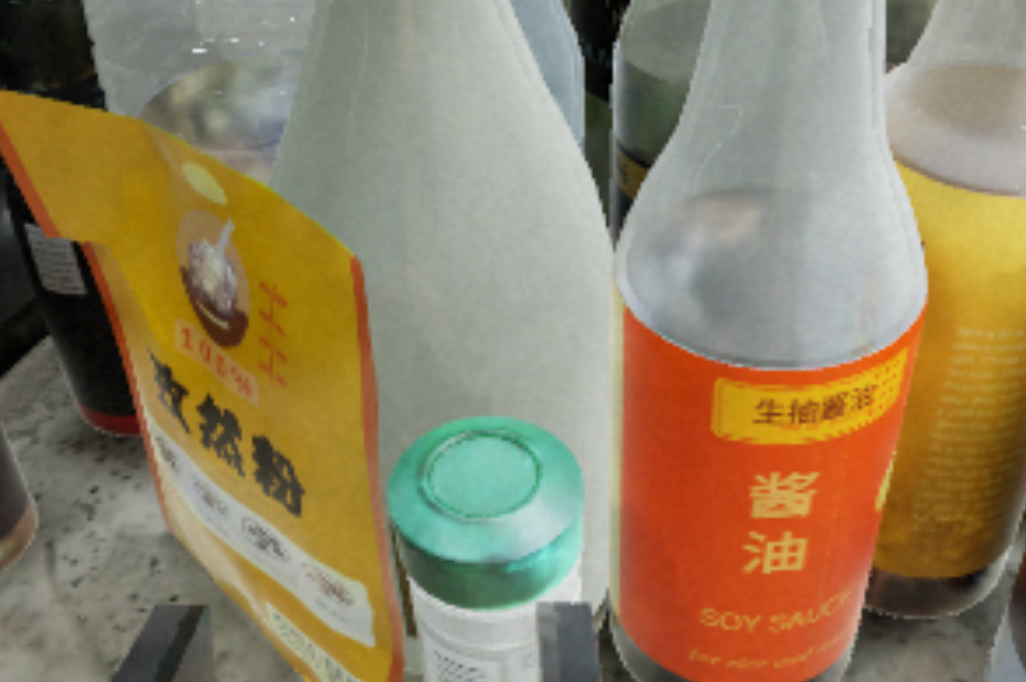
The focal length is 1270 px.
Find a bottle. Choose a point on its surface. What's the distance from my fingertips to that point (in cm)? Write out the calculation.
Where the fingertips would meet: at (377, 664), depth ≈ 17.6 cm
Bottle: at (786, 131), depth ≈ 23.9 cm
Forward = object depth - fingertip depth = 23.9 - 17.6 = 6.3 cm
Right of the fingertips ≈ 7.1 cm
Down from the fingertips ≈ -8.4 cm
Distance = √(forward² + right² + down²) = √(6.3² + 7.1² + (-8.4)²) = 12.7 cm
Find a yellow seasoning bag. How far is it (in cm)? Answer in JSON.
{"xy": [271, 414], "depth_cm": 29.0}
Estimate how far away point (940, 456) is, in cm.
32.2
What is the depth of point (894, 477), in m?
0.332
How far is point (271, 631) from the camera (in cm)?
36.7
